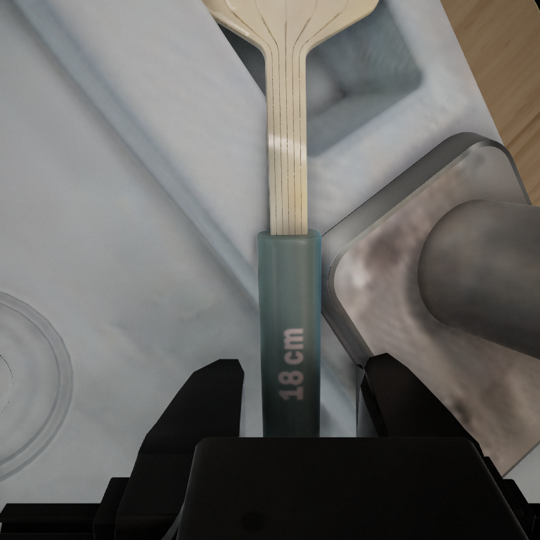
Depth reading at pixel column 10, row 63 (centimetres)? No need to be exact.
14
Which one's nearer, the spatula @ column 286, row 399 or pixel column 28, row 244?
spatula @ column 286, row 399
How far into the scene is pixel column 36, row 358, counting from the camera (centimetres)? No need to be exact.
17
